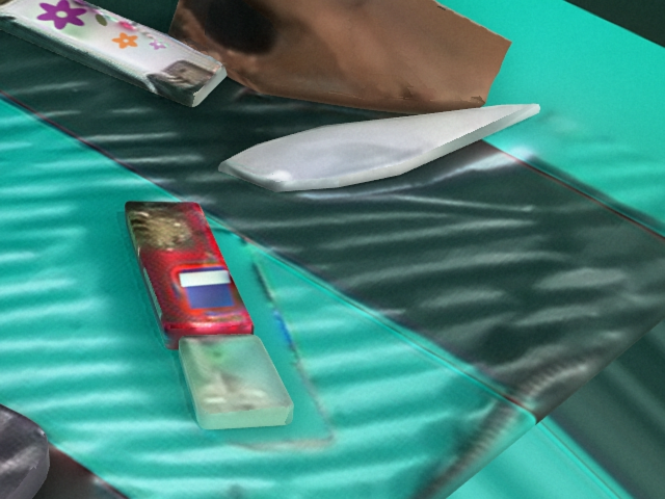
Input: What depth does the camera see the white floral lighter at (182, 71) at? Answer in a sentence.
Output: From where the picture was taken, the white floral lighter at (182, 71) is about 458 mm away.
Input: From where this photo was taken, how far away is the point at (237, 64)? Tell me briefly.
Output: The point at (237, 64) sits 461 mm from the camera.
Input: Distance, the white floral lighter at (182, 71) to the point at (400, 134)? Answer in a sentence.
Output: The straight-line distance between the white floral lighter at (182, 71) and the point at (400, 134) is 75 mm.
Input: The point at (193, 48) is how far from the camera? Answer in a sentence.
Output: The distance from the camera to the point at (193, 48) is 466 mm.
